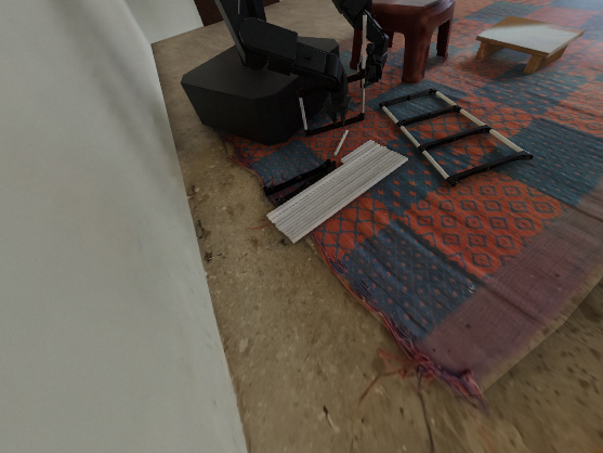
the low wooden stool at pixel x=540, y=42 z-depth (inches) ... 44
the black crossbar at pixel x=315, y=180 camera range (inches) ... 38
range to the point at x=342, y=162 (inches) ... 40
